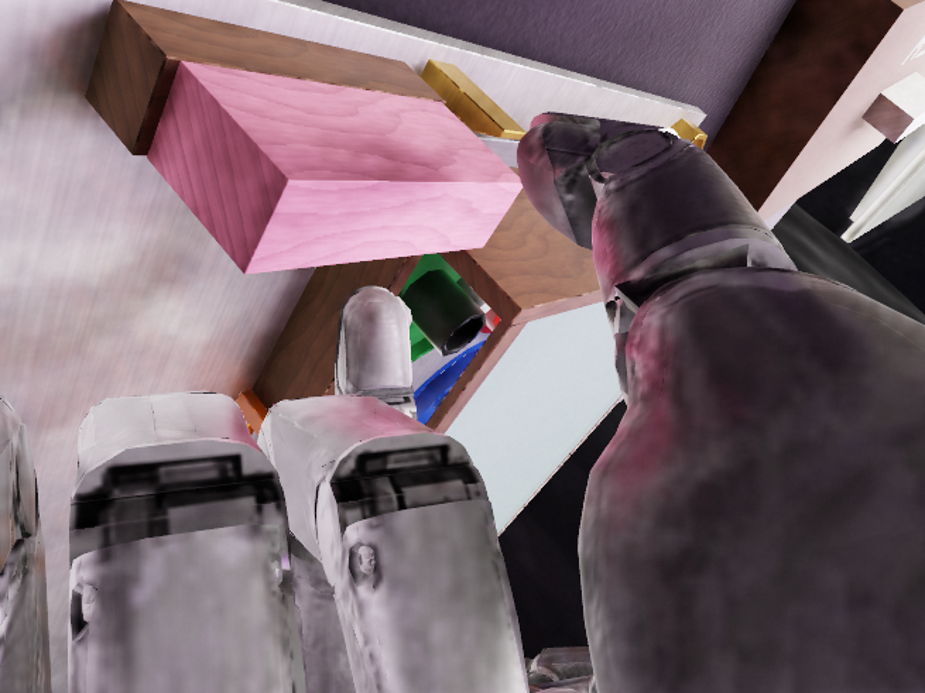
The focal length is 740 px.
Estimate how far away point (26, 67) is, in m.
0.111
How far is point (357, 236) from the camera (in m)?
0.125
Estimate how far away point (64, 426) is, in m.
0.178
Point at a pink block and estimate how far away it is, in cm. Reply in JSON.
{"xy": [225, 134], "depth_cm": 10.8}
